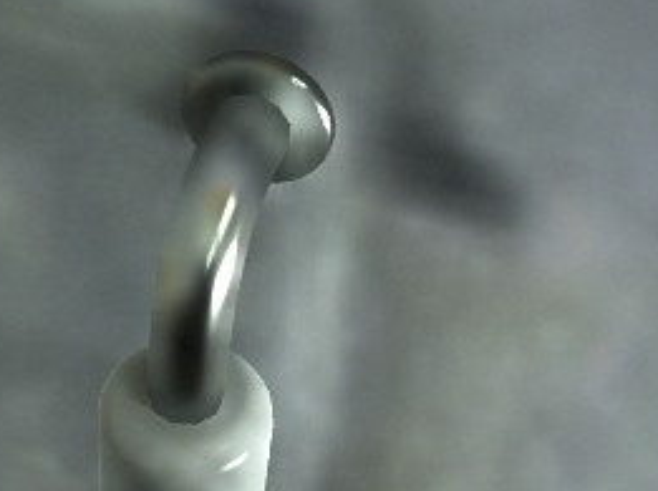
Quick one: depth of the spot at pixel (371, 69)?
I'd say 0.15 m.

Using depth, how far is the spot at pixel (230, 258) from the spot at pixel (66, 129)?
The distance is about 0.03 m.

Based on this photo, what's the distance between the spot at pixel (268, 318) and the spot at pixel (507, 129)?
Estimated: 0.04 m.

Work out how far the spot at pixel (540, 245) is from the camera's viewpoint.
It's about 0.16 m away.

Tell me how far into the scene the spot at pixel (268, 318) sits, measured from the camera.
Looks like 0.18 m.

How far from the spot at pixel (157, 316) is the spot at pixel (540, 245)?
It's about 0.04 m.

